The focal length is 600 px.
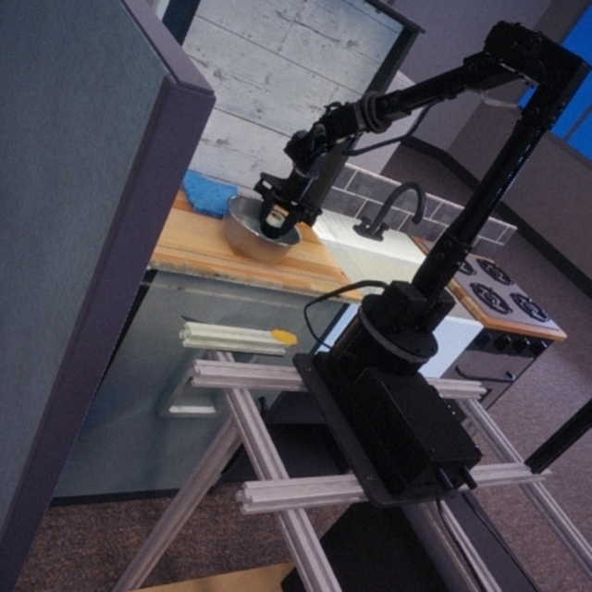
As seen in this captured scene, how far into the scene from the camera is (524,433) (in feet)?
6.727

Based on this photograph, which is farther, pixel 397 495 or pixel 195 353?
pixel 195 353

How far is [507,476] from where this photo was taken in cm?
72.8

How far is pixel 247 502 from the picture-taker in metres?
0.503

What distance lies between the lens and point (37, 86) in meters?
0.774

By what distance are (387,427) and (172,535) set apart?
0.999 ft

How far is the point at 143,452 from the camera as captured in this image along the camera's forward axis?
977mm

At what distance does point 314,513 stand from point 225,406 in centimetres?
43.8

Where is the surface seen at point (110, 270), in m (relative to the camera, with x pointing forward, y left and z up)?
(0.531, 0.164, 0.023)

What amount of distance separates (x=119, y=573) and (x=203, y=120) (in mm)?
775

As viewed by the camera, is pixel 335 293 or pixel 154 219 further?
pixel 335 293

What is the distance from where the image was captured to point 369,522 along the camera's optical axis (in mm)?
755

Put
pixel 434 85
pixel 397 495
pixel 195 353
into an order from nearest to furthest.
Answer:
pixel 397 495 < pixel 434 85 < pixel 195 353

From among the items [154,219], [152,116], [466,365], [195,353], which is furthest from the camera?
[466,365]

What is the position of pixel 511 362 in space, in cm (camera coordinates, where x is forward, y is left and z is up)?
(131.7, -47.4, -14.5)

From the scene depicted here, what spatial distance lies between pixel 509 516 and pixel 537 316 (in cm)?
63.9

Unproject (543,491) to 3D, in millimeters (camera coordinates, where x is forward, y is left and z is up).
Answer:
(795, -328, -259)

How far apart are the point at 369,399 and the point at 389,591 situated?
0.271 m

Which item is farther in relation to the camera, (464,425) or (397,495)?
(464,425)

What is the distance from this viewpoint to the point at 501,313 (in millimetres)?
1186

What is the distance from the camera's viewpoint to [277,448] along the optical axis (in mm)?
1313

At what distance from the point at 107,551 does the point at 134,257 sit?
0.641 m

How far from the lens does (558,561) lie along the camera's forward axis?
1.576 metres
